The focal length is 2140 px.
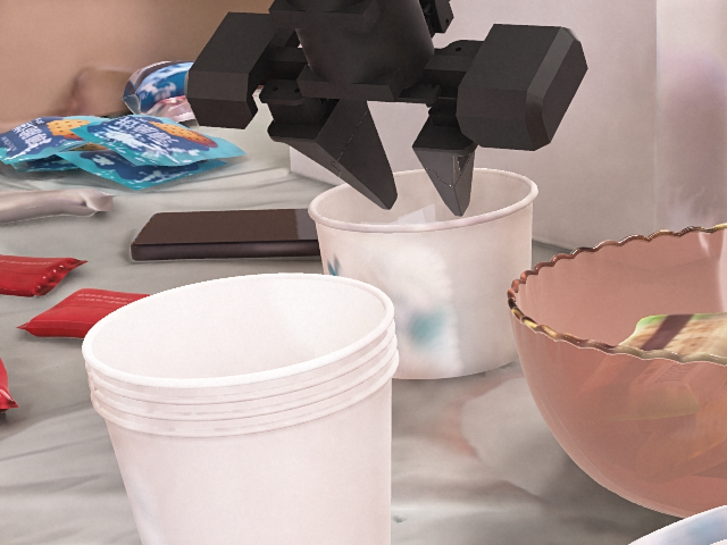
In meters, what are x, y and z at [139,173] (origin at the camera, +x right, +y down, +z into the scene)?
(-0.148, -0.066, 1.412)

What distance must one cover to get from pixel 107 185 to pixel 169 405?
2.228 feet

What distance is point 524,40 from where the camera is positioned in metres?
0.954

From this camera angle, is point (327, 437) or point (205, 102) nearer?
point (327, 437)

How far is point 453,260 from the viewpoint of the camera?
1001 mm

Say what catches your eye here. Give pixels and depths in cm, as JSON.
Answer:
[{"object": "snack bar", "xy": [28, 209], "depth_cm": 133.2}, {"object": "blue snack pack", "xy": [148, 89], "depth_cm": 156.3}, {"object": "black phone", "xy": [269, 228], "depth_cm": 125.6}, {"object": "blue sachet", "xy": [133, 134], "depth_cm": 141.6}, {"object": "red wafer bar", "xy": [30, 268], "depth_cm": 121.9}]

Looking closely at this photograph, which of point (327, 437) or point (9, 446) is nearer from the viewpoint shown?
point (327, 437)

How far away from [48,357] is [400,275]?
203 millimetres

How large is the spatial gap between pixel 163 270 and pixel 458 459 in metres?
0.344

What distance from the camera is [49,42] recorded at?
158.0 centimetres

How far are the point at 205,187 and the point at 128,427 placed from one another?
2.144ft

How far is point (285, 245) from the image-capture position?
4.033ft

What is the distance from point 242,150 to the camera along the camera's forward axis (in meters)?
1.461

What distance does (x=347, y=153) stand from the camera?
1.019 meters

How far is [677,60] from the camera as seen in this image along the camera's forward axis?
1.135 meters

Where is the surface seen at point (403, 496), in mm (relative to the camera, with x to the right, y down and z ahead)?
(17, 93, 885)

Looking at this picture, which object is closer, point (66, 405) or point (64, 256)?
point (66, 405)

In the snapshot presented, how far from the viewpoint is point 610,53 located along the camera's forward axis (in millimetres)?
1153
